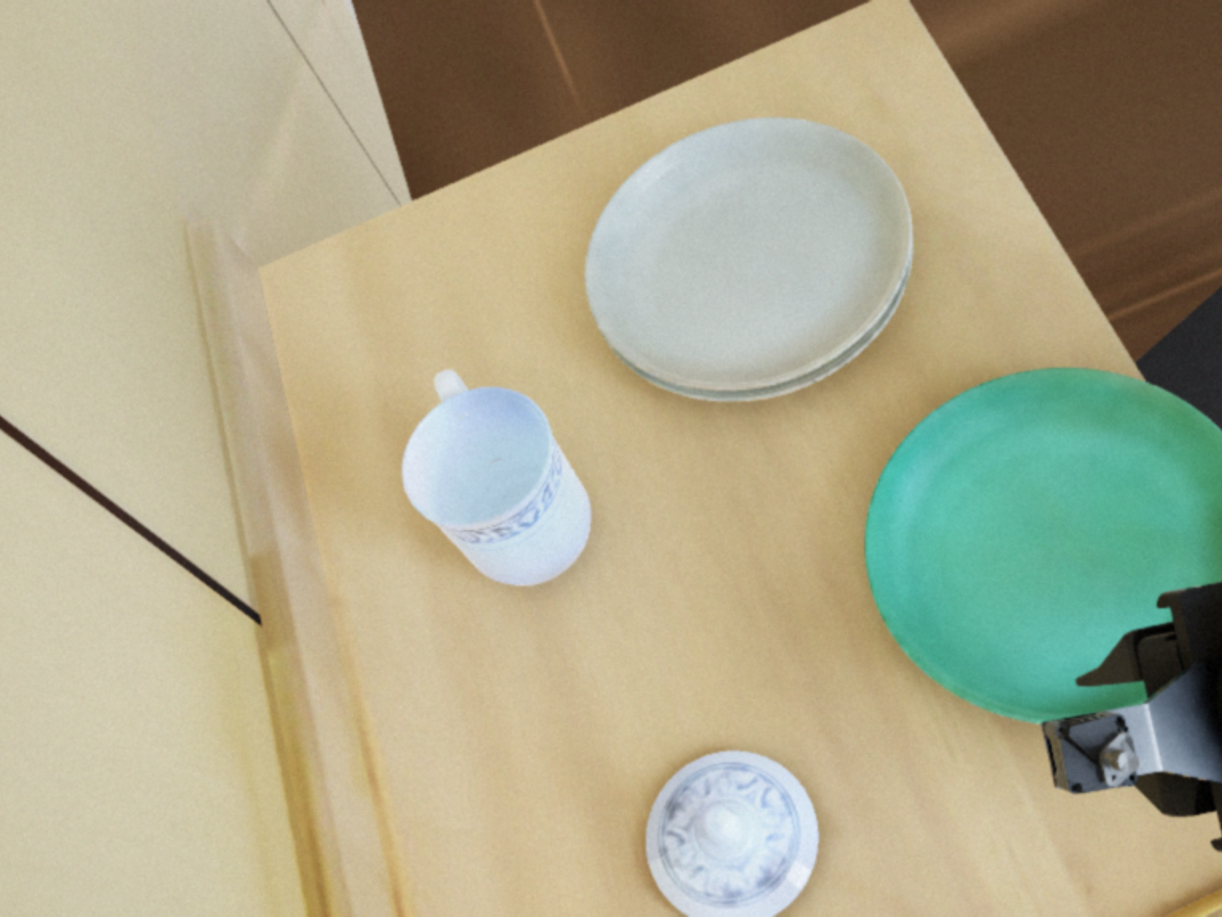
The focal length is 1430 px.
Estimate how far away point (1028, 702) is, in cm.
70.9
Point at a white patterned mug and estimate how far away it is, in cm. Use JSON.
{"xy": [497, 484], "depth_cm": 84.7}
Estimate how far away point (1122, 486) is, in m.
0.757
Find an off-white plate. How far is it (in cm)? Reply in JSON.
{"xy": [762, 255], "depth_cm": 87.6}
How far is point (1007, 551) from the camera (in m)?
0.757
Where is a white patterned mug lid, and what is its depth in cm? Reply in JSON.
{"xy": [715, 806], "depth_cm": 69.9}
